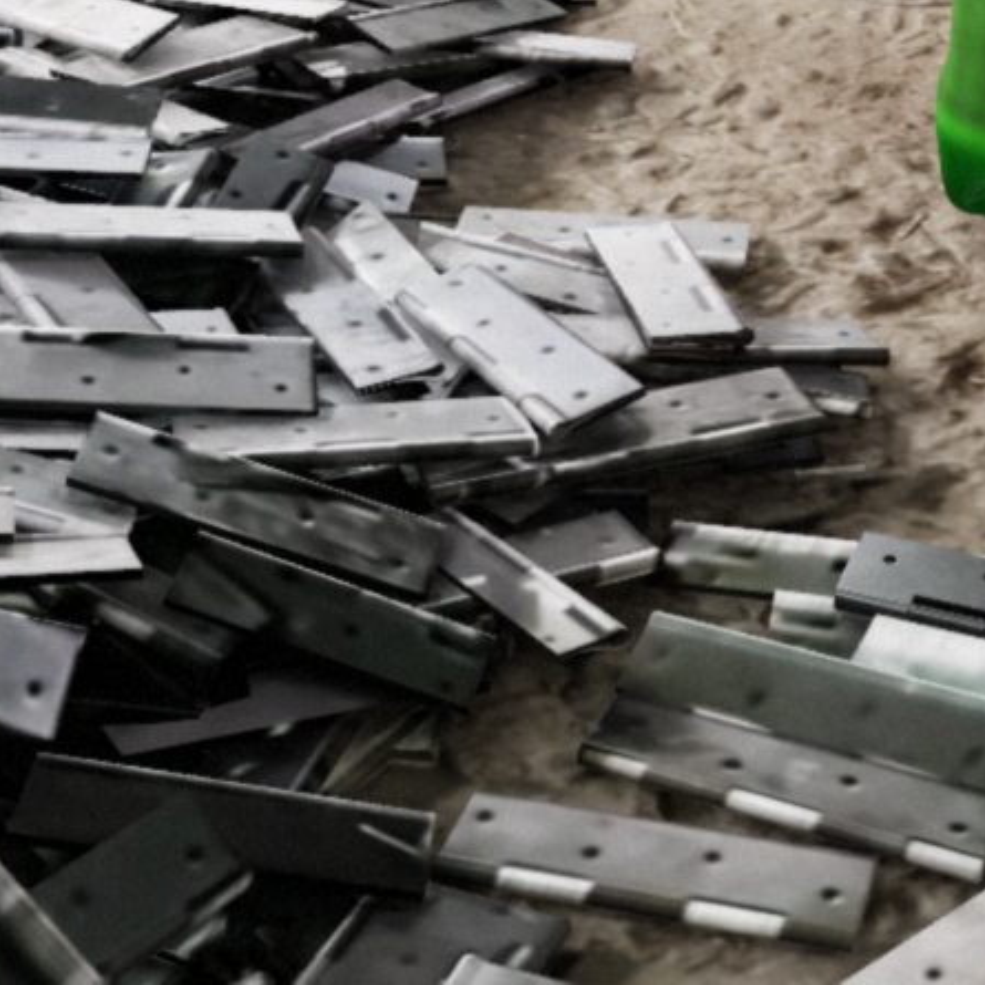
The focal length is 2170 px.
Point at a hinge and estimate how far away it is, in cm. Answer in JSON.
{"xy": [160, 231], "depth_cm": 83.1}
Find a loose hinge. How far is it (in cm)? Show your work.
Location: (547, 868)
Edge pixels: (451, 831), (867, 905)
Size in pixels = sqrt((867 - 451)**2 + (905 - 831)**2) = 423 px
True size ~ 12.0 cm
Distance from the camera = focal length * true size / size in pixels = 2170 * 12.0 / 423 = 61.6 cm
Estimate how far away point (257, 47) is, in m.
0.974
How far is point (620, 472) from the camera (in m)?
0.742
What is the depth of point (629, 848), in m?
0.625
